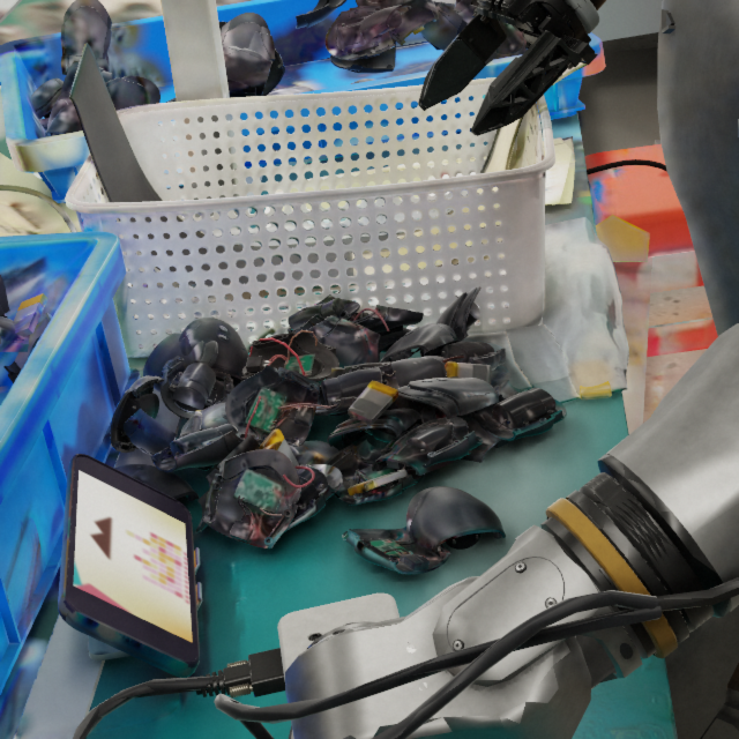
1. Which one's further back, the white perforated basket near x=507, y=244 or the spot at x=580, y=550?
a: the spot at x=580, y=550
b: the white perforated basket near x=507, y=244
b
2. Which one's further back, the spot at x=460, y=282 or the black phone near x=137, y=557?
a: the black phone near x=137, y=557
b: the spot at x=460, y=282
b
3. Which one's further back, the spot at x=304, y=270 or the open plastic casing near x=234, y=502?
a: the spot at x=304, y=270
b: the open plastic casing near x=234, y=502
a
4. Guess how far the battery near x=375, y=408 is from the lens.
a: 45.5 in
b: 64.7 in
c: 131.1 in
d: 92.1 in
a
